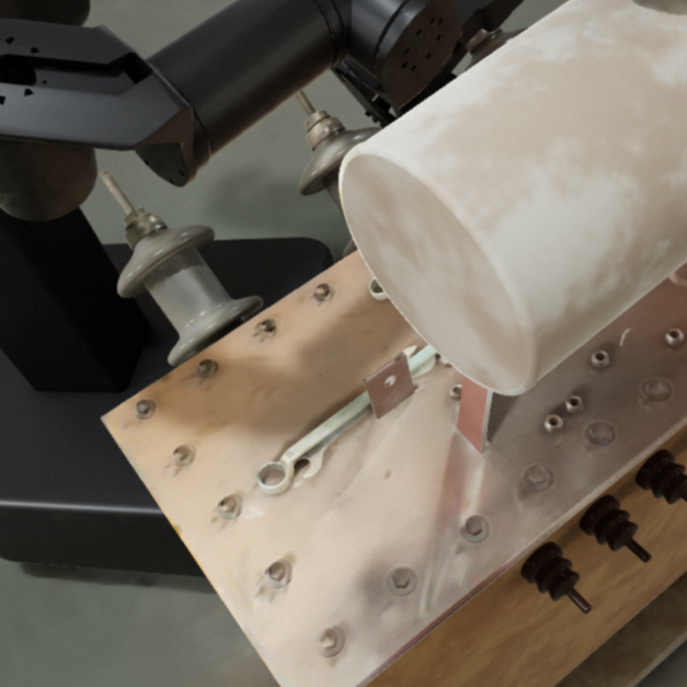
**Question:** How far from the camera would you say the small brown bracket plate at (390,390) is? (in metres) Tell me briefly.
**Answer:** Its depth is about 0.749 metres.

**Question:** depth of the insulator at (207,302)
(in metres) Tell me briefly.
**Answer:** Close to 0.921 metres.

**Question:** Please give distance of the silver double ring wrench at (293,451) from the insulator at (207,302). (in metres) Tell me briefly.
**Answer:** 0.257 metres or so.

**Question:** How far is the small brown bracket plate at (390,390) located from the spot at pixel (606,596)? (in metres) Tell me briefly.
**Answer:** Around 0.517 metres.

